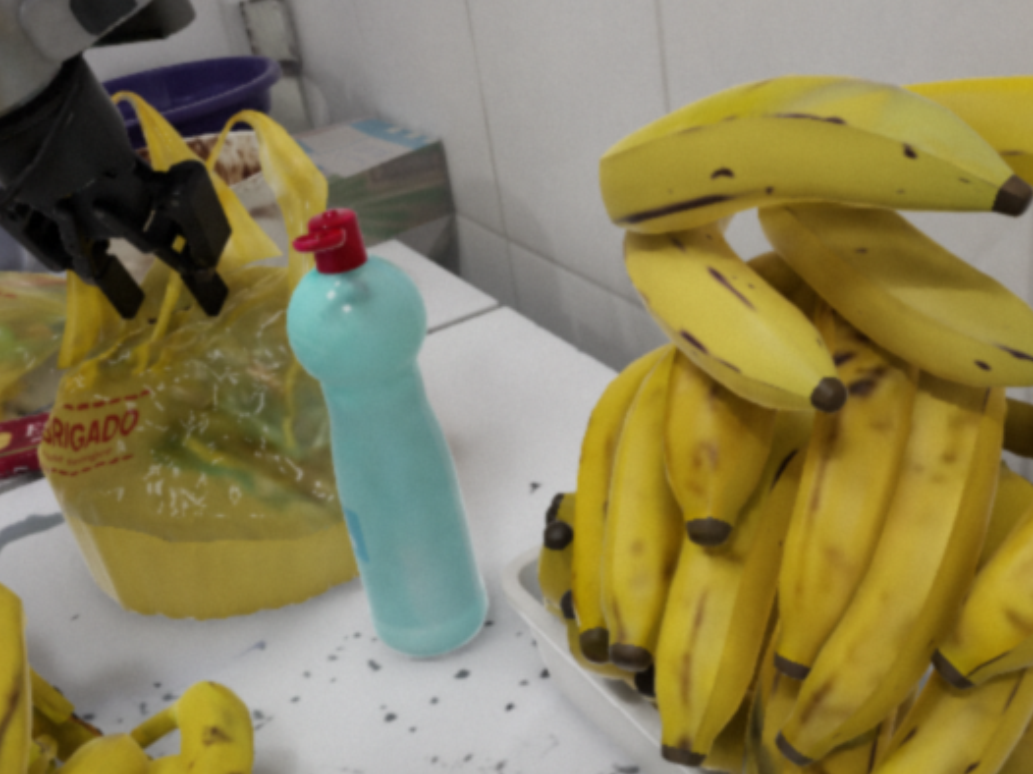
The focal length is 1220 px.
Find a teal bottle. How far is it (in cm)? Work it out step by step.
Pixel: (433, 590)
Edge pixels: (334, 470), (447, 444)
Apparent span = √((447 − 334)² + (470 − 444)²) = 116 px
Actual span ≈ 5.6 cm
Depth = focal length × actual span ÷ apparent span = 1220 × 5.6 ÷ 116 = 58.9 cm
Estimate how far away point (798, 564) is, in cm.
36.8
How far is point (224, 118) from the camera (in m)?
1.275
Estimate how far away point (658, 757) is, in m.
0.500
